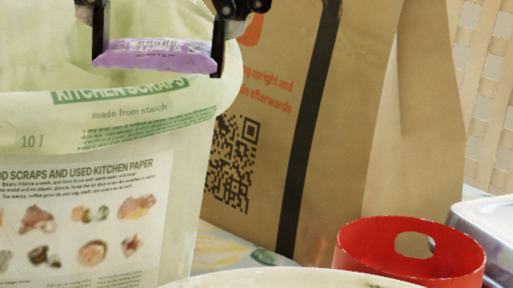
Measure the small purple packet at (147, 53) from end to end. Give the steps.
Physical size ~ 6.5 cm
Endpoints: (104, 51), (209, 57)
Size in pixels = sqrt((209 - 104)**2 + (57 - 51)**2) = 105 px
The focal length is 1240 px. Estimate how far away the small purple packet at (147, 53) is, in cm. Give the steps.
Distance from the camera = focal length * physical size / size in pixels = 1240 * 6.5 / 105 = 76.8 cm
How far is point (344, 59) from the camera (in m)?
1.018
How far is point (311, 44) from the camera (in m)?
1.040
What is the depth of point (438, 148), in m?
1.091
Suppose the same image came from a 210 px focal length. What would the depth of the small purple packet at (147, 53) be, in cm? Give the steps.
Distance from the camera = focal length * physical size / size in pixels = 210 * 6.5 / 105 = 13.0 cm
